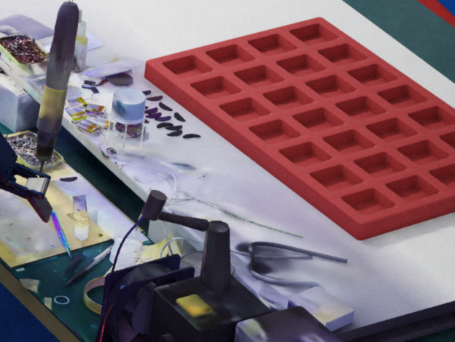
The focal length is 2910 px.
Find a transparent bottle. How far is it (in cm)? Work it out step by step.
Pixel: (123, 140)
Opposite edges: (108, 131), (142, 135)
Size in the image = √((142 − 108)² + (135 − 131)²) = 34 px
Real size ≈ 5.2 cm
Distance = focal length × real size / size in the image = 2910 × 5.2 / 34 = 445.1 cm
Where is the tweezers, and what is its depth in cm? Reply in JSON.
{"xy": [81, 272], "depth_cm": 416.3}
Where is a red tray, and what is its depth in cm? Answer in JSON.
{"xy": [394, 179], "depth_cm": 426.9}
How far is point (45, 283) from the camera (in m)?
4.139
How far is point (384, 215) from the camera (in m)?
4.177
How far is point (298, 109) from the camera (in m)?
4.424
